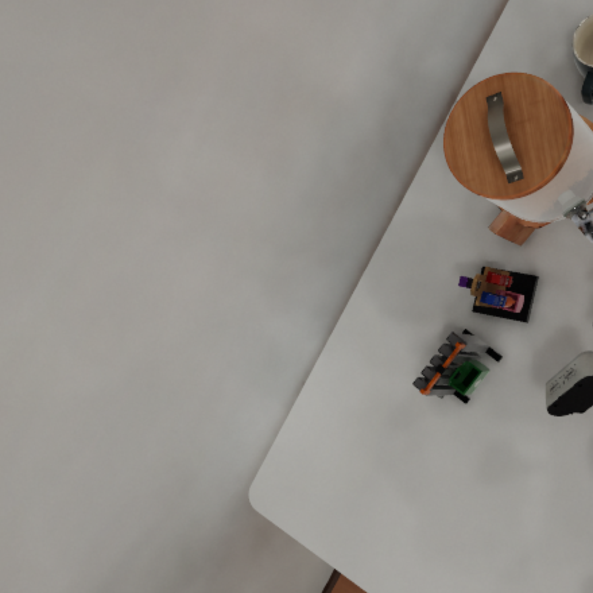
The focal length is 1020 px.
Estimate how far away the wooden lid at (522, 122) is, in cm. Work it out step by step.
True size ≈ 15.2 cm
Opposite edges: (461, 184), (556, 89)
Size in the image = sqrt((556 - 461)^2 + (184 - 89)^2) = 134 px
Depth = focal length * true size / size in the image = 1020 * 15.2 / 134 = 115.7 cm
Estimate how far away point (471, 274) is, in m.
1.553
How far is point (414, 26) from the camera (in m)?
1.393
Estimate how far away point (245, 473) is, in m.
1.699
